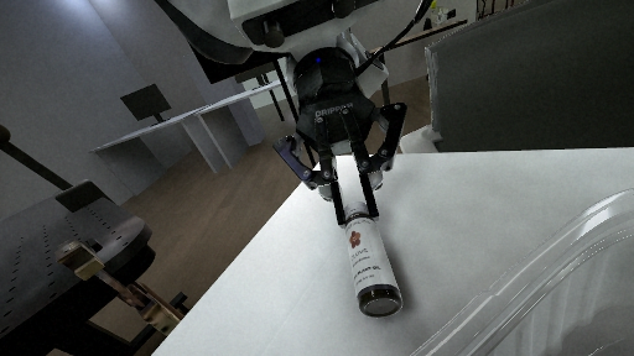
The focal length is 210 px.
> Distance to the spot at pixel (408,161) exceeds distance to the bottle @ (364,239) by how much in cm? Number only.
11.2
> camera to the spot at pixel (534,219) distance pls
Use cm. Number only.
14.4
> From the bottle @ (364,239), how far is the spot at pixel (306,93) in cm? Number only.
14.8
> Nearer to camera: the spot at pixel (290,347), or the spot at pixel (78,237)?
spot at pixel (290,347)
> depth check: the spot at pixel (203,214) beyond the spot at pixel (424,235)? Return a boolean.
true
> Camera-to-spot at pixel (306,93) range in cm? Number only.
20.5
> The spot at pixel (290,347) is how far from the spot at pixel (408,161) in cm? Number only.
21.4
